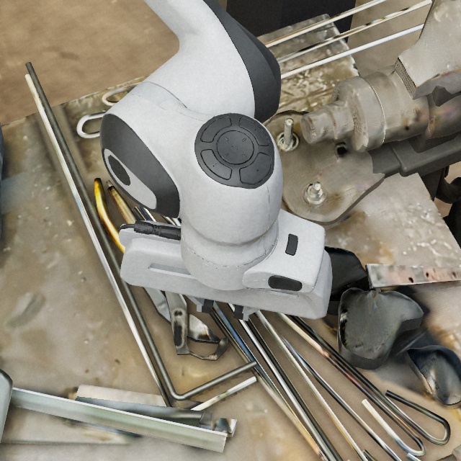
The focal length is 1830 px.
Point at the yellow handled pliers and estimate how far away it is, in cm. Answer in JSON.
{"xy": [166, 305], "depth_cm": 192.8}
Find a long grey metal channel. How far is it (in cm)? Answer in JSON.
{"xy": [52, 404], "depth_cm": 185.9}
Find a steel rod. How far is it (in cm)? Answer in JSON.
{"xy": [299, 400], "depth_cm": 188.3}
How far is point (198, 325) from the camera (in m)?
1.919
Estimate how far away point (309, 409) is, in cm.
188.1
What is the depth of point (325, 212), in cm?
198.9
